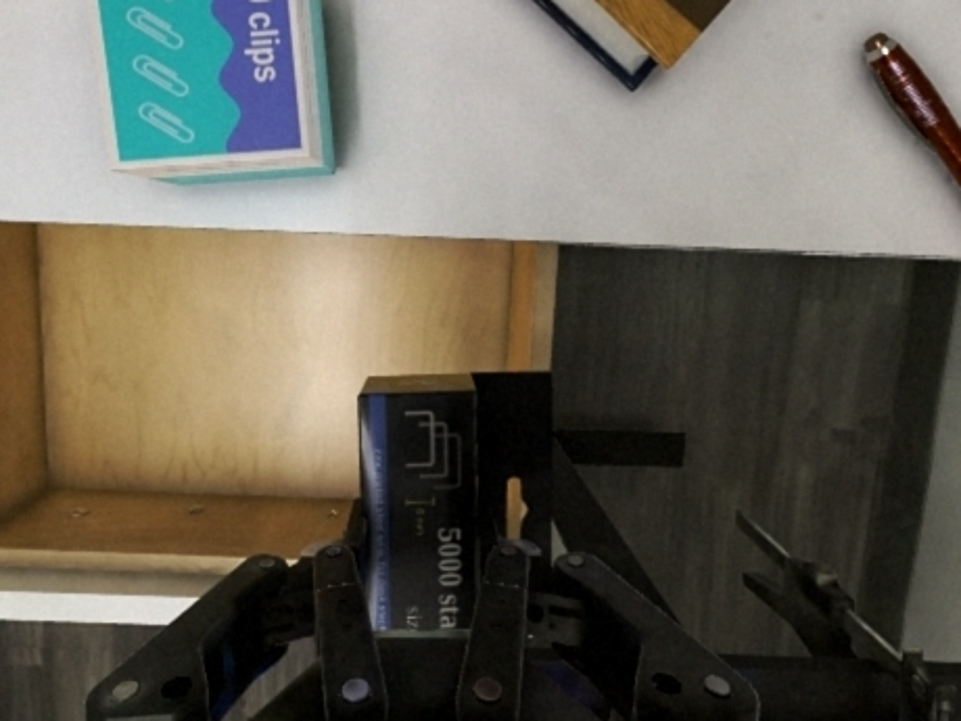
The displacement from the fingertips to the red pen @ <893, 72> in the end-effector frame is 198 mm right, 178 mm up and 36 mm forward.
